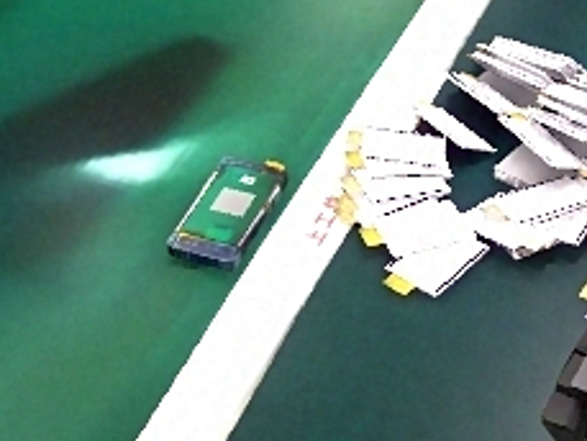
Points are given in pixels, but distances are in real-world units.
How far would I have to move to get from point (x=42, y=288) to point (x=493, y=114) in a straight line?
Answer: 1.3ft.
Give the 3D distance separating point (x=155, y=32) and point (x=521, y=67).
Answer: 1.1ft.
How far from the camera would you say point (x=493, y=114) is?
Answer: 4.0ft.
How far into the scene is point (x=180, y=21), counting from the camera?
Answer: 4.4ft.
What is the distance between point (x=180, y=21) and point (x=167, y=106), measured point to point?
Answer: 0.4ft.
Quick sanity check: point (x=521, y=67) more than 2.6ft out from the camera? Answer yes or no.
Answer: Yes.
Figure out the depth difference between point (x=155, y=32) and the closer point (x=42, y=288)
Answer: 0.8ft.
